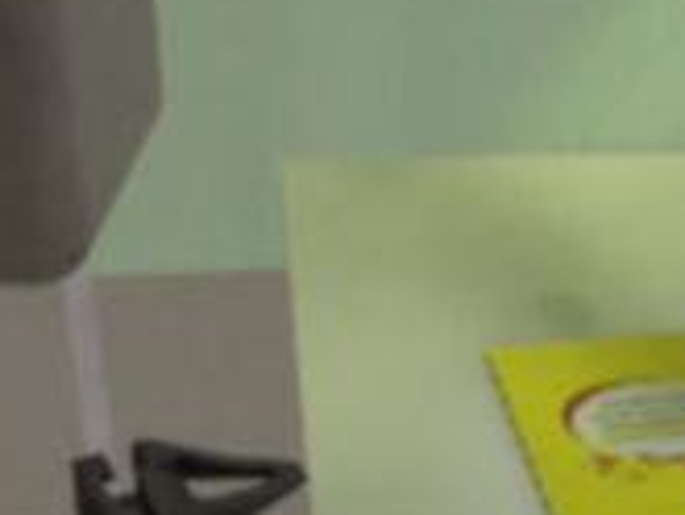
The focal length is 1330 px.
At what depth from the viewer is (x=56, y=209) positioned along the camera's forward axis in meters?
0.488

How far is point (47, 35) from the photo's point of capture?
46.0cm

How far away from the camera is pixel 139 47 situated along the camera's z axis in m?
0.571

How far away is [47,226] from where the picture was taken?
0.489m
